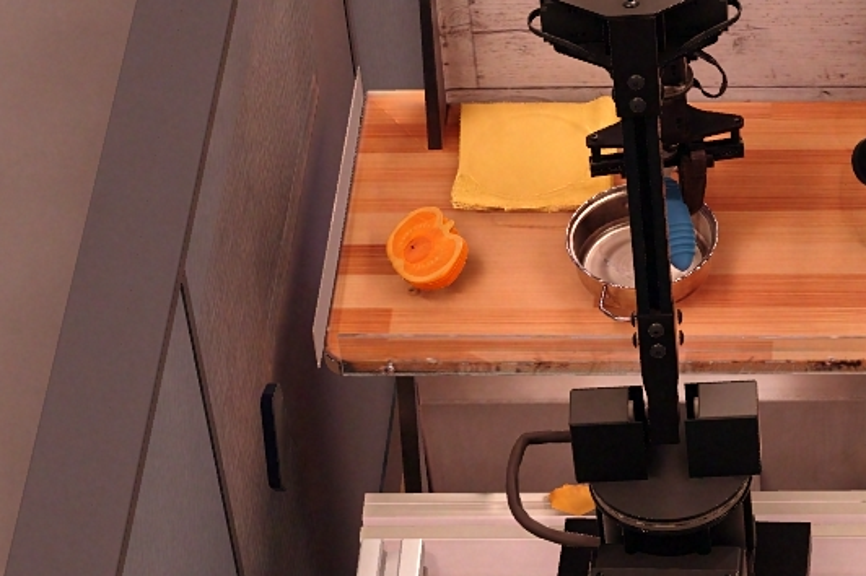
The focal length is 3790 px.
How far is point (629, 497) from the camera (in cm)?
218.5
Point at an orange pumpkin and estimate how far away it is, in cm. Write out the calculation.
Position in the image: (412, 253)
Opposite edges: (401, 276), (454, 222)
Size in pixels = √((454 − 401)² + (276 − 222)²) = 76 px
True size ≈ 4.9 cm
Depth = focal length × true size / size in pixels = 3790 × 4.9 / 76 = 244.4 cm
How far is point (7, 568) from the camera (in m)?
2.039
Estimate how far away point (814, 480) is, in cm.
252.8
